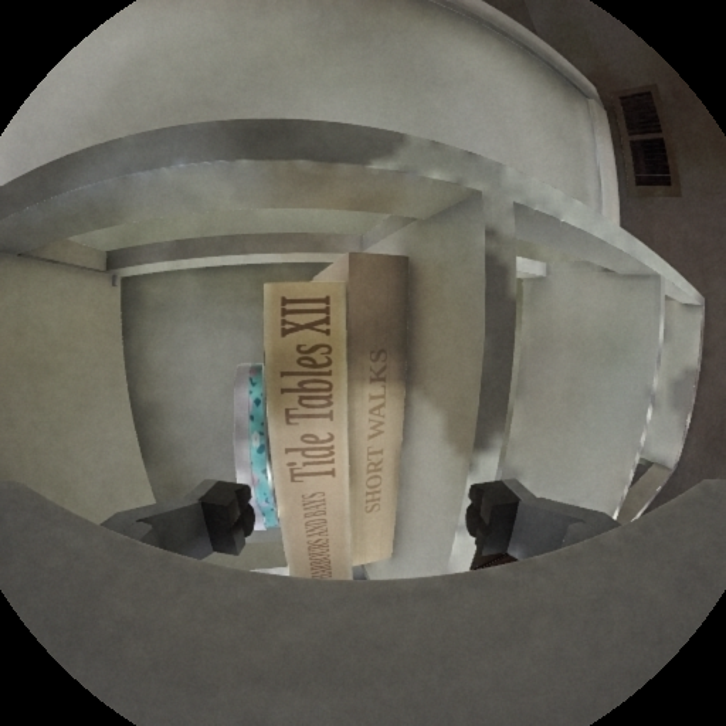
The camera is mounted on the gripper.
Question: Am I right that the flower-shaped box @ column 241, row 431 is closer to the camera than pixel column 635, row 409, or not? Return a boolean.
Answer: true

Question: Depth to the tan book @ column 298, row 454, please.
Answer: 0.139 meters

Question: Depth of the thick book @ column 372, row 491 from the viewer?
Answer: 0.165 meters

